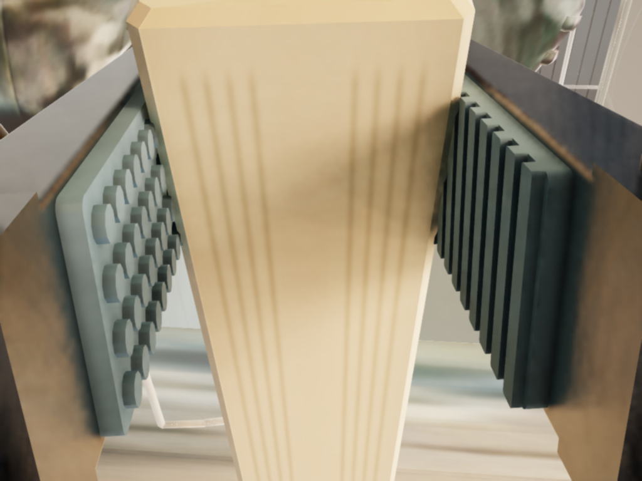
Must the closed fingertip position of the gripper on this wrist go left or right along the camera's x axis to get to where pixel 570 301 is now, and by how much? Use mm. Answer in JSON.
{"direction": "right", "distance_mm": 22}

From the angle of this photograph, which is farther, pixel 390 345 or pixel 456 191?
pixel 390 345

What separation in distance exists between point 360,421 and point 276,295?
42 mm

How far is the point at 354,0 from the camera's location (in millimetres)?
69

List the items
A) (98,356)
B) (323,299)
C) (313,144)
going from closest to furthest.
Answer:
(98,356), (313,144), (323,299)

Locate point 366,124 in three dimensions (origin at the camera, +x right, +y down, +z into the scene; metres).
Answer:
(0.005, -0.012, 0.078)

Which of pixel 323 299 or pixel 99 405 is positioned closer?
pixel 99 405

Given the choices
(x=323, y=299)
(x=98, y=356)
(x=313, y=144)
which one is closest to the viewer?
(x=98, y=356)

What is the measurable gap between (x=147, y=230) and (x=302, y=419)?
6.9 centimetres

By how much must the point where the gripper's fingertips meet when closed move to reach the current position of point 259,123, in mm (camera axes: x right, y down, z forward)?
(-3, 6, -33)

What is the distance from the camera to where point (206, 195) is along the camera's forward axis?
86mm

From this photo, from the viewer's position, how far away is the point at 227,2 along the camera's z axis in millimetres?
69

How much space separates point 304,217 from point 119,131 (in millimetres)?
27

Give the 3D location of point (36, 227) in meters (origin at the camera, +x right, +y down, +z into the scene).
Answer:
(-0.019, -0.001, 0.049)

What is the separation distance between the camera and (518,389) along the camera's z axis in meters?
0.063

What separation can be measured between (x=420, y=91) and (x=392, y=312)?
0.040 meters

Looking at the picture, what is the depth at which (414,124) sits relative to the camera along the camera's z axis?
0.078 metres

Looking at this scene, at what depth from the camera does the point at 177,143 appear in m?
0.079

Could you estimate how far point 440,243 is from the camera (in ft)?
0.299

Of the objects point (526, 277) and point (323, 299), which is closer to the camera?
point (526, 277)

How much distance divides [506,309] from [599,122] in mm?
18

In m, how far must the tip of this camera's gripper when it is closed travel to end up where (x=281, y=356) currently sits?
0.036

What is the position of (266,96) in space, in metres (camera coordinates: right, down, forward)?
(-0.006, -0.015, 0.075)

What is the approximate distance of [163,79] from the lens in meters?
0.073

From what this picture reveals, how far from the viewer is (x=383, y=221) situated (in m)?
0.090
